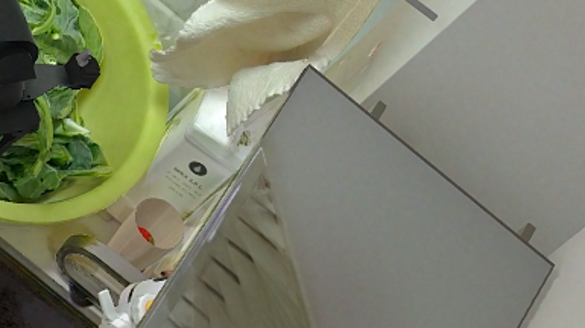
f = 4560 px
Euclidean distance the beige towel at x=274, y=50 to the surface at x=283, y=107:
1 foot
Distance (the beige cup at x=169, y=222, the surface at x=169, y=322):
2 feet
the surface at x=450, y=227 distance from lens:
14 feet
the surface at x=0, y=251 camera distance:
15 feet
viewer distance to the surface at x=169, y=322:
13 feet
the beige towel at x=274, y=50 camera depth:
15 feet
Euclidean distance the surface at x=132, y=11 to the surface at x=0, y=251:
1 foot
